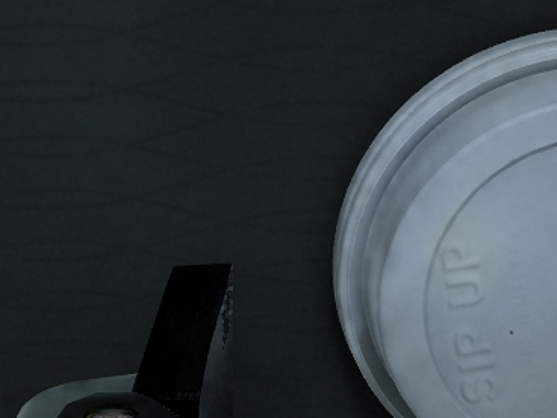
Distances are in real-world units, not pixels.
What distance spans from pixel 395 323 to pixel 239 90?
50mm

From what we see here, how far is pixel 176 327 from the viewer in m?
0.14

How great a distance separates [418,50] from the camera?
0.21 meters

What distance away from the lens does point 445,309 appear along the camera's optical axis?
8.45 inches

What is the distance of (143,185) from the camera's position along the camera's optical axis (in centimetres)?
22.5

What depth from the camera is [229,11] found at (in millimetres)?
213

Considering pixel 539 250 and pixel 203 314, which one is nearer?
pixel 203 314

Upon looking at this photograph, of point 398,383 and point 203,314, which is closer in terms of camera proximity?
point 203,314

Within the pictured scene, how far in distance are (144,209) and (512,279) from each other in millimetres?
68

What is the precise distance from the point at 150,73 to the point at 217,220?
0.03m

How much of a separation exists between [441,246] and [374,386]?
1.41 inches

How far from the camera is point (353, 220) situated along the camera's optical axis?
22.0 centimetres

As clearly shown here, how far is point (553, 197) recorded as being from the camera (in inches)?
8.15

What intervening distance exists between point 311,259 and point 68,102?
0.175 ft

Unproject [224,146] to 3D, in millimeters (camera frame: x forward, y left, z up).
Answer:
(222, 10, 11)

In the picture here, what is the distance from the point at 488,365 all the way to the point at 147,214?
68 millimetres

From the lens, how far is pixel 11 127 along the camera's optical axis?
8.74 inches

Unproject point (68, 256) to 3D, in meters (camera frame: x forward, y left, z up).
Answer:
(0.231, 0.040, -0.009)

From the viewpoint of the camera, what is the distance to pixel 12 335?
237mm

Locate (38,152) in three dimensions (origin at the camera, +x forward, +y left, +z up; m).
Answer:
(0.224, 0.044, 0.010)
